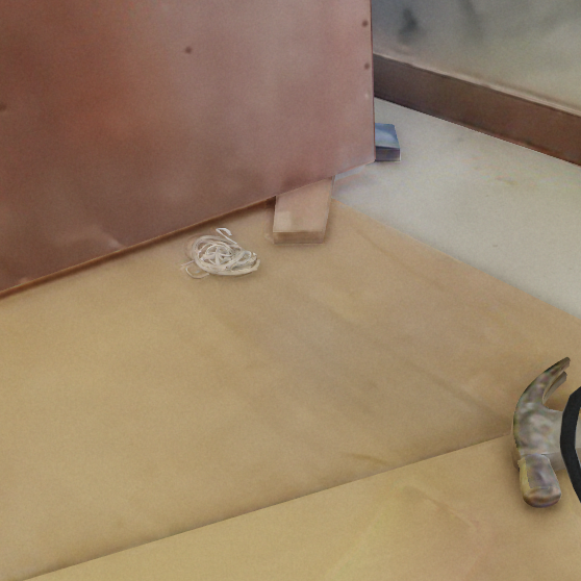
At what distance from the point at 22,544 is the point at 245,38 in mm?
511

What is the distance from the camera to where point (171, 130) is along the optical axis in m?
0.829

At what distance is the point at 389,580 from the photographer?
0.579m

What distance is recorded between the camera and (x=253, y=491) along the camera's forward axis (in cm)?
66.4

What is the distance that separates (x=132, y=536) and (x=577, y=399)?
1.438 ft

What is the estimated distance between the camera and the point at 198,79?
2.649 feet

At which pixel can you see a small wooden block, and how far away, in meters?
(291, 219), 0.904 meters

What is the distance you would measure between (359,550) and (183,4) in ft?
1.672

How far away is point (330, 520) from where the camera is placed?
2.028ft

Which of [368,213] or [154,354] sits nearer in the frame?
[154,354]

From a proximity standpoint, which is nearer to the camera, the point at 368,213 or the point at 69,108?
the point at 69,108

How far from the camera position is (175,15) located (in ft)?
2.483

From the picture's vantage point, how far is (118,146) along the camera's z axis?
813mm

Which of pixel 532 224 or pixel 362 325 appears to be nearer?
pixel 362 325

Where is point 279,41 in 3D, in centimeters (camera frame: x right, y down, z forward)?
(-1.1, -25.7, 82.1)

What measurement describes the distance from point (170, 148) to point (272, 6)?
0.584ft

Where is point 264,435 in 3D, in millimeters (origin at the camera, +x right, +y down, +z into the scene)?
(-22, 126, 706)

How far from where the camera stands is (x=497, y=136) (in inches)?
40.98
